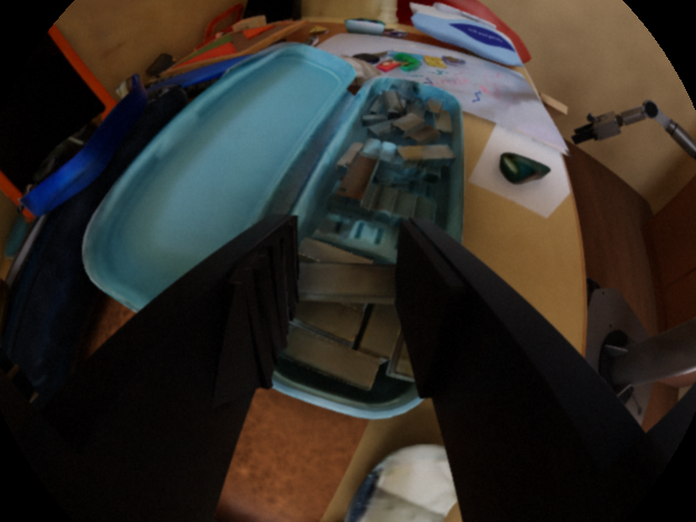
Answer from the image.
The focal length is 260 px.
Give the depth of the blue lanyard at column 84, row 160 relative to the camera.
0.067 metres
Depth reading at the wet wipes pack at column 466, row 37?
0.229 metres
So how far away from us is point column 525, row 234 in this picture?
0.130 metres
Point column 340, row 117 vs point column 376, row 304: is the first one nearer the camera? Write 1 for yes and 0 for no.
0
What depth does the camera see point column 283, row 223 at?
0.068 metres
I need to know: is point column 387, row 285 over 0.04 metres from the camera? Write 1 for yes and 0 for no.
1
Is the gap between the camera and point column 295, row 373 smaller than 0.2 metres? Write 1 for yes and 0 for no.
1
